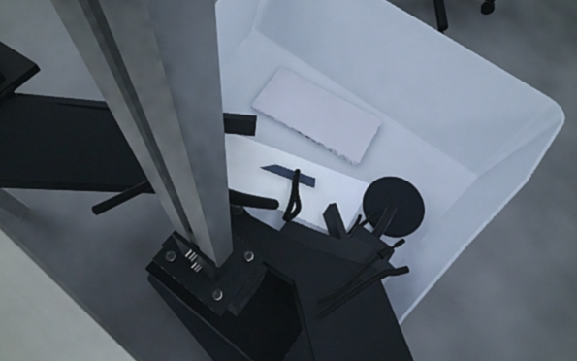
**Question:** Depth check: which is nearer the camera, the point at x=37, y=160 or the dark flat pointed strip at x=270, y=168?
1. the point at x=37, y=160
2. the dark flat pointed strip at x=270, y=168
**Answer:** 1

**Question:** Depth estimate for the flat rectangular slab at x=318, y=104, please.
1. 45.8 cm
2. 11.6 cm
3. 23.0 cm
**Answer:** 1

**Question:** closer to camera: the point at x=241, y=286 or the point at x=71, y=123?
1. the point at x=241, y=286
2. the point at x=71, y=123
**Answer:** 1

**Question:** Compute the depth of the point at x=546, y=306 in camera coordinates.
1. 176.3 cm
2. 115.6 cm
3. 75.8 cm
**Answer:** 2

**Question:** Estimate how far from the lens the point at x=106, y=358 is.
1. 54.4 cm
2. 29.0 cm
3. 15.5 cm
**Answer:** 2

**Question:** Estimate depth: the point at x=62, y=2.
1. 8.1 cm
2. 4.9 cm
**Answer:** 1

